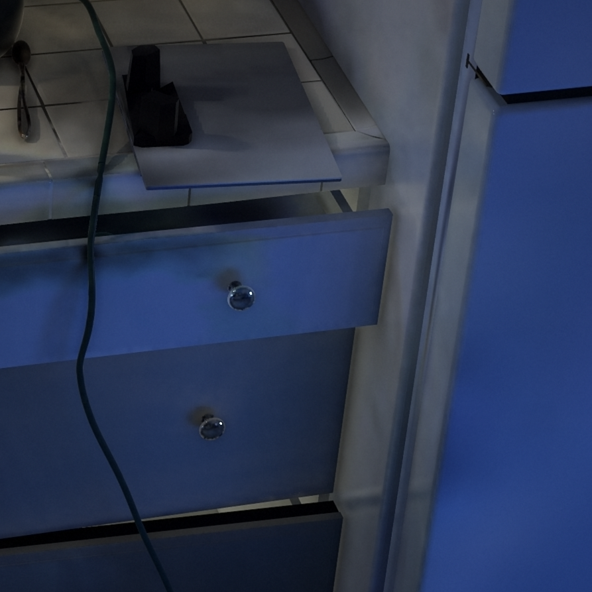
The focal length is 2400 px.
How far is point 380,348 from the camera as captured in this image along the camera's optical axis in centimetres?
277.8

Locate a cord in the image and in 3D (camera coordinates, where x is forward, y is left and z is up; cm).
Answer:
[100,439], at (268.2, 21.8, -16.0)

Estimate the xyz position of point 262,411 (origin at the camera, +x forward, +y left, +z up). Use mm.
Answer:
(2869, 40, -138)

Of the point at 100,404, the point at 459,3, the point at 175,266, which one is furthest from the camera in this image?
the point at 100,404

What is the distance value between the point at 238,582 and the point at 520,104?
2.711 feet

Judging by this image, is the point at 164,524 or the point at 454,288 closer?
the point at 454,288

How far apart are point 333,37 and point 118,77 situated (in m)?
0.268

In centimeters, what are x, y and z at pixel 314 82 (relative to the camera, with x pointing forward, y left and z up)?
(277.6, -2.1, 24.7)

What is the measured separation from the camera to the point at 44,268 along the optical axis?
255.6cm

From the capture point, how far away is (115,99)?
8.874ft

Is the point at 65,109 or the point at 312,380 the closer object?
the point at 65,109

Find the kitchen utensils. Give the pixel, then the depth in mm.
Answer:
[22,59], 2735 mm

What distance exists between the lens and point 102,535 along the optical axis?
2.895 m

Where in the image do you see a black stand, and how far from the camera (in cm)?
(143,99), 259.7 cm

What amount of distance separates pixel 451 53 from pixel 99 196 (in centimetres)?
40.7

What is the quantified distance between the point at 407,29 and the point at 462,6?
0.464 feet

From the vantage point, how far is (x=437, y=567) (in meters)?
2.769

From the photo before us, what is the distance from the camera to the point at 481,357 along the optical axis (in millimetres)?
2603

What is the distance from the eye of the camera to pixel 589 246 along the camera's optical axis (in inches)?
100.82

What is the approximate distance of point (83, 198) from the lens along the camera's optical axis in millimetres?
2583
